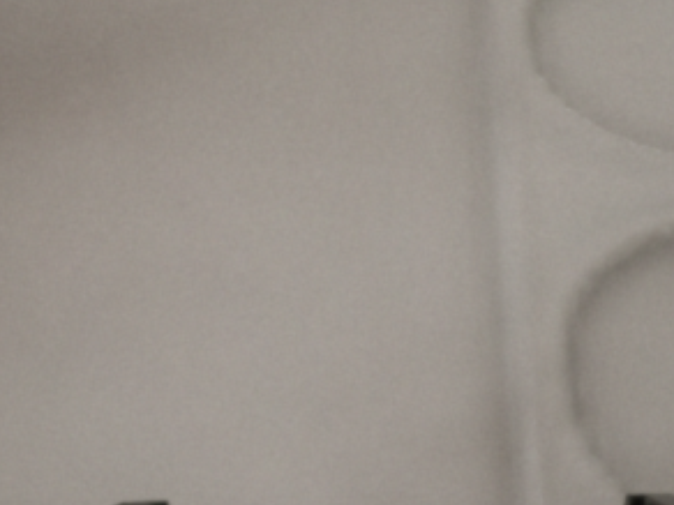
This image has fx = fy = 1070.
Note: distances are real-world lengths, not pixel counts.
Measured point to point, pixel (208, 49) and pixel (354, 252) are 7.4 cm apart.
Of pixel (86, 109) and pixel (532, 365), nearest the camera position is pixel (532, 365).
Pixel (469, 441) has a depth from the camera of 20.1 cm.
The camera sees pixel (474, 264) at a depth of 22.9 cm.
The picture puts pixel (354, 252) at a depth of 23.0 cm.
